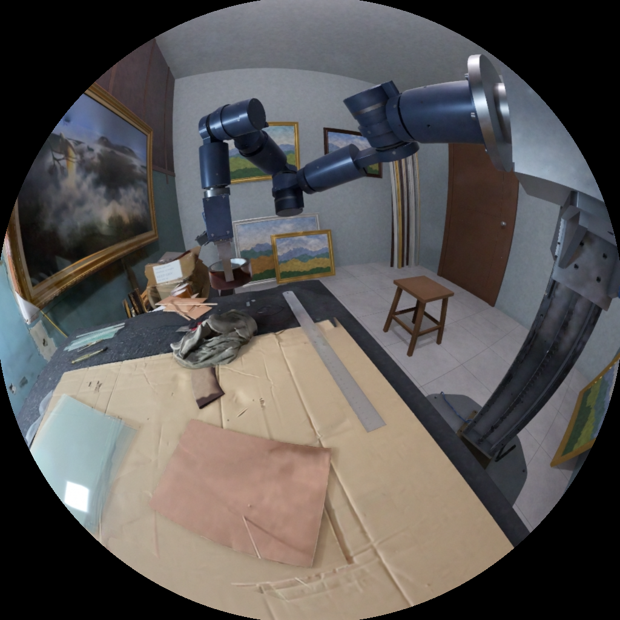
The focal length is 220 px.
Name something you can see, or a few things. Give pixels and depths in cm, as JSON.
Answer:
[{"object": "glass pane", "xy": [96, 430], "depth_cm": 18.1}, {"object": "grey cloth rag", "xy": [217, 333], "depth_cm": 39.0}, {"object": "metal ruler", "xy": [368, 413], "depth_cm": 26.7}, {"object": "reddish-brown board", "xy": [239, 489], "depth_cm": 17.3}, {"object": "brown tape roll", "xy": [217, 280], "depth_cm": 42.5}]

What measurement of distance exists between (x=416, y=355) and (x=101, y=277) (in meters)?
1.995

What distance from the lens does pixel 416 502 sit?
14.9 centimetres

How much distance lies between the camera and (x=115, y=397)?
10.35 inches

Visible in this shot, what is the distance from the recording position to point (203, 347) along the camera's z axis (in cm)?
37.3

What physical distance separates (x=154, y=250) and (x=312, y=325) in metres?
1.637

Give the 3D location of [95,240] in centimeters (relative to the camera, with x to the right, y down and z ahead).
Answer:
(-98.9, -32.3, 60.9)

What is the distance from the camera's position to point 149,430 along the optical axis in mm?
225

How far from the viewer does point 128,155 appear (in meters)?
0.752

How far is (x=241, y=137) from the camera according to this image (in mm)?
301

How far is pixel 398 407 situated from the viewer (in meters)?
0.270

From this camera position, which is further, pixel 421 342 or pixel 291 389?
pixel 421 342

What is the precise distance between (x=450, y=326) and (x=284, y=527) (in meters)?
2.055

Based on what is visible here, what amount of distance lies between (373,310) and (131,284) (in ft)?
6.422

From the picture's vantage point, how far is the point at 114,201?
2.391 ft

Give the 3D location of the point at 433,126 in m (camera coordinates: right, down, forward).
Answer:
(0.174, -0.258, 0.189)

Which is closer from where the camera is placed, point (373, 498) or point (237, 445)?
point (373, 498)

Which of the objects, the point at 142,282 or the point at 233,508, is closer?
the point at 233,508
